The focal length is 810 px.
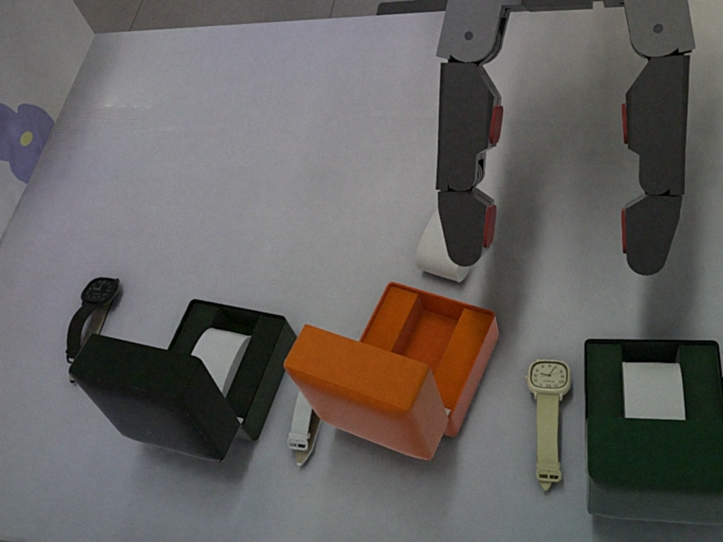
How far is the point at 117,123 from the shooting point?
0.965 meters

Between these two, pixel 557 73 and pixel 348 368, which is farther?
pixel 557 73

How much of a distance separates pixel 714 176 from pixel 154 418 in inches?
21.07

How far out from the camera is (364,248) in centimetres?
78.6

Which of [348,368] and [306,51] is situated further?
[306,51]

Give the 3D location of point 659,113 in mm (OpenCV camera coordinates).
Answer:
(192, -101, 518)

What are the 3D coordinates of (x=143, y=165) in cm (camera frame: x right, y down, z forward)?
(-24.8, -12.0, 91.7)

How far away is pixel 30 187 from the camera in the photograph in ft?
3.083

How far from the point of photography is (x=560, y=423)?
0.650m

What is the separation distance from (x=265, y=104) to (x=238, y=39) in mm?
127

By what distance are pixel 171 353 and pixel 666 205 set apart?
362 mm

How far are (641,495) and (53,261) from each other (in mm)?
645

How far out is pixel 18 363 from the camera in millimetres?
806

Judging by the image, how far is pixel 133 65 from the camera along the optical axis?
101.7 centimetres

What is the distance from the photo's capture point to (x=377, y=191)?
82.0cm

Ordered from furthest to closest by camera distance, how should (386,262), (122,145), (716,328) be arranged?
(122,145), (386,262), (716,328)

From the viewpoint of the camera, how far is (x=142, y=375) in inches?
23.11
